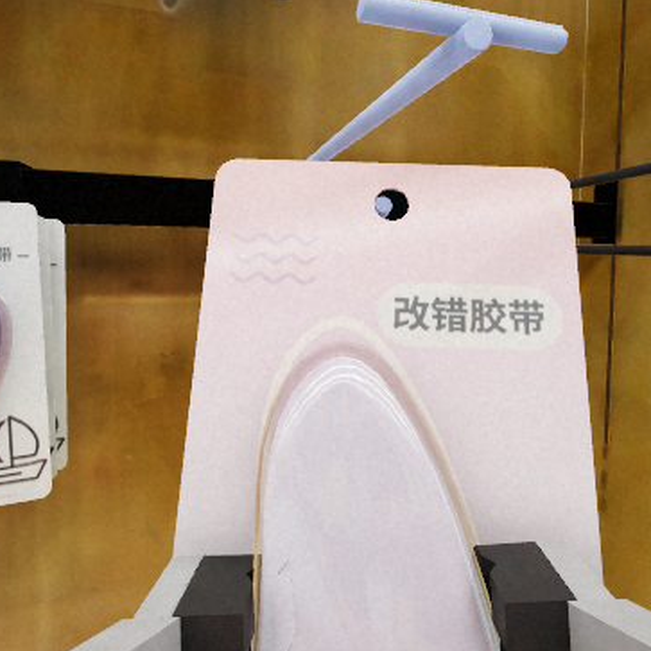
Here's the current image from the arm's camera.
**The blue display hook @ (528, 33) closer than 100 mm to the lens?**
yep

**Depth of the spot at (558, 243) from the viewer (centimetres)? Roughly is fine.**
9 cm

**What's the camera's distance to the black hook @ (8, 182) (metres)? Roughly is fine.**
0.26 m

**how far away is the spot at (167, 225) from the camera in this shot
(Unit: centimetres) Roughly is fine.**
28 cm

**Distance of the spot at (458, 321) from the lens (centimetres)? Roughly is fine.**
9 cm

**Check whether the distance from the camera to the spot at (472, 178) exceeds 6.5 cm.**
yep

